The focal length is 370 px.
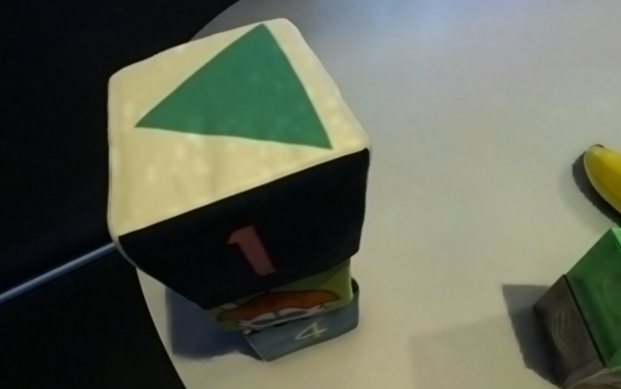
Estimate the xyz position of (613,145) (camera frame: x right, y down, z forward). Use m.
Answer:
(0.279, -0.051, 0.401)

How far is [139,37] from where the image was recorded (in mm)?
782

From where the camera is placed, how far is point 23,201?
35.79 inches

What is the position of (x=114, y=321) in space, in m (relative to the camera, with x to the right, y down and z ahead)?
(-0.594, 0.378, 1.055)

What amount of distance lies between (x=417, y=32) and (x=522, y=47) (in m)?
0.13

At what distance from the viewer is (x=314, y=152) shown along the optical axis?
0.10 meters

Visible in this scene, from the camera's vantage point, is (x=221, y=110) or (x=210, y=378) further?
(x=210, y=378)

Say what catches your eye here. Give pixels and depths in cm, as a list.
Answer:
- soft cube [265,120]: 10.8 cm
- grey block [583,376]: 25.8 cm

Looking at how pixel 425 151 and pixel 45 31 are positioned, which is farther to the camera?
pixel 45 31

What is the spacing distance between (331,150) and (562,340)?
252mm

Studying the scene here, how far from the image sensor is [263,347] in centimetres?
25.7

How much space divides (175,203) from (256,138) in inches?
1.16

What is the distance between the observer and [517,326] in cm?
30.6

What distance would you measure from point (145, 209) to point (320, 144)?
52mm

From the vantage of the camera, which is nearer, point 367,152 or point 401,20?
point 367,152

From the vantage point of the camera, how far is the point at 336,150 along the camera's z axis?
105 millimetres

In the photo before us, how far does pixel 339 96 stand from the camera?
117 mm

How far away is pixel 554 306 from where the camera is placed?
29.0cm
